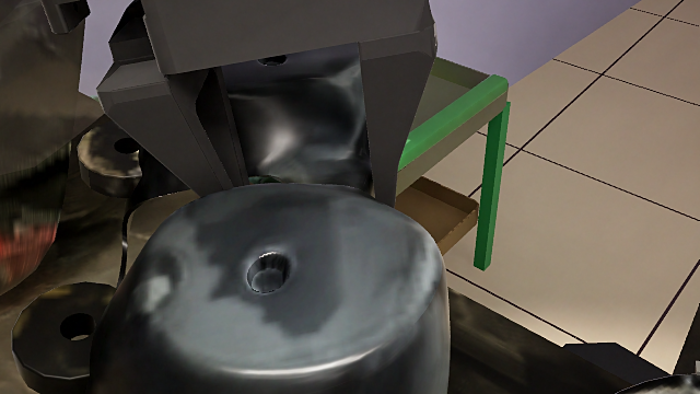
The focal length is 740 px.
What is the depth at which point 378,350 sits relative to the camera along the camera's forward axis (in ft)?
0.56

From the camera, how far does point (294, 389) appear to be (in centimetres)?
17.0

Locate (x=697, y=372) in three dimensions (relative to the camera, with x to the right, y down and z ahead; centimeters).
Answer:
(11.3, 5.7, 24.1)

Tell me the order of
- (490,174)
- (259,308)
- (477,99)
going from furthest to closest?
(490,174) > (477,99) > (259,308)

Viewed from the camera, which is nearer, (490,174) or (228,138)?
(228,138)

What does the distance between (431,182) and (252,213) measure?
1618mm

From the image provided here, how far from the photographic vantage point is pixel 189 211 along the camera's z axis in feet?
0.66

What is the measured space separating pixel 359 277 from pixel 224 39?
2.67 inches

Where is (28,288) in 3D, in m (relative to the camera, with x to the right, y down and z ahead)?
(-0.151, 0.043, 0.348)

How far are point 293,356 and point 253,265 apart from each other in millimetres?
28

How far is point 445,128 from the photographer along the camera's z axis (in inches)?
51.70

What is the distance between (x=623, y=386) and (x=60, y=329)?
21.3 centimetres

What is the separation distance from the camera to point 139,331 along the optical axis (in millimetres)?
184

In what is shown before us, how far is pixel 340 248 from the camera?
18.7 centimetres

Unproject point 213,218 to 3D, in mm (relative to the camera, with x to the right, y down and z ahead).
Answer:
(-37, 6, 199)

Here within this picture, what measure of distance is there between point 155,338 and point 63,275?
0.644 ft

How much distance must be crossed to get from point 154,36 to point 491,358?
19.7 cm

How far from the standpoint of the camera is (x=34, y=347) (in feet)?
0.68

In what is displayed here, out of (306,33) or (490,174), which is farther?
(490,174)

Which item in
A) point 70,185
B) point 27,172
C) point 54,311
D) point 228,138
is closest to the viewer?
point 54,311

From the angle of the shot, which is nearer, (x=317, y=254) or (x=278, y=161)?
(x=317, y=254)

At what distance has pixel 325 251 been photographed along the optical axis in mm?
188

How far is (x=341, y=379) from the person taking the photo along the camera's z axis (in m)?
0.17
